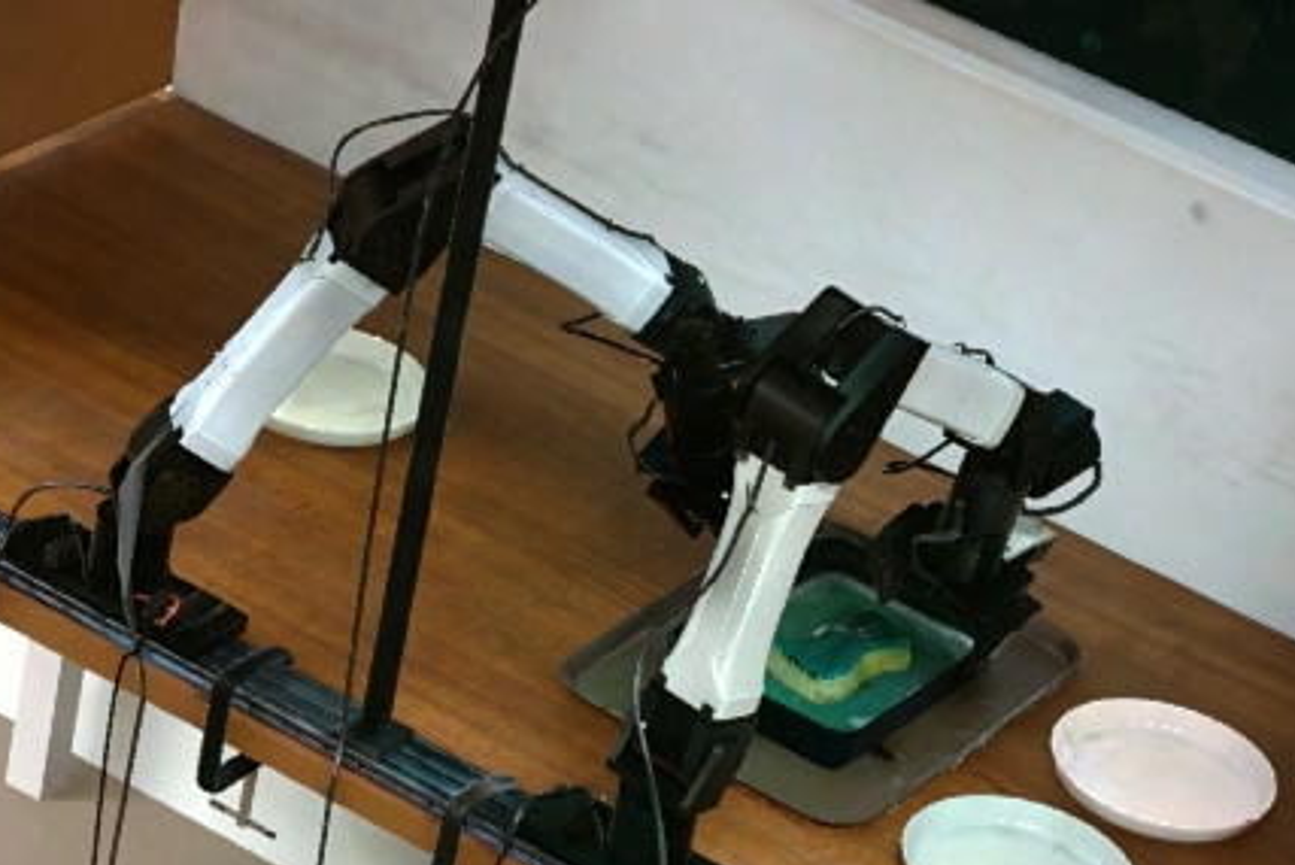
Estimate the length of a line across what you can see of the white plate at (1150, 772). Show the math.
Physical size ≈ 18.4 cm
Edges: (1052, 734), (1270, 807)
Size in pixels = √((1270 - 1052)² + (807 - 734)²) = 230 px
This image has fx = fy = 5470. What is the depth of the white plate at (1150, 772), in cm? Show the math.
Distance = focal length × physical size / size in pixels = 5470 × 18.4 / 230 = 437.6 cm
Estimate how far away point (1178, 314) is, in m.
4.59
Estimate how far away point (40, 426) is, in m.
4.53
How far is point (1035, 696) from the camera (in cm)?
445.3
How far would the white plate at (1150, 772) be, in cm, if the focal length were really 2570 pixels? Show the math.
Distance = focal length × physical size / size in pixels = 2570 × 18.4 / 230 = 205.6 cm
